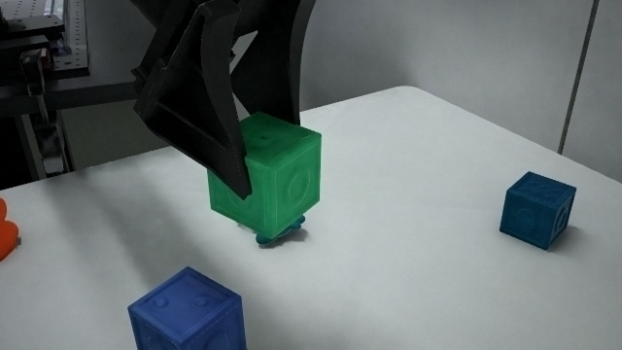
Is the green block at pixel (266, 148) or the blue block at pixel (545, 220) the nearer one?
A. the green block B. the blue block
A. the green block
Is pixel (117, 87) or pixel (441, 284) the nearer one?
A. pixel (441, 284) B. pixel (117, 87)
A. pixel (441, 284)
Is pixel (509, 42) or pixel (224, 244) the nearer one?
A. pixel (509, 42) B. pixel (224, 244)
B. pixel (224, 244)
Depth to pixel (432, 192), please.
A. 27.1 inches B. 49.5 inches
A. 27.1 inches
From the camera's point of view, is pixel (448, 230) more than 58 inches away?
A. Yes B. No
B. No
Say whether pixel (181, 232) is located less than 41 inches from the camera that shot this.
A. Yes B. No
A. Yes
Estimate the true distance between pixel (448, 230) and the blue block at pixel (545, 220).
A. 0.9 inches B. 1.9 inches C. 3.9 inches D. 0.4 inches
C. 3.9 inches
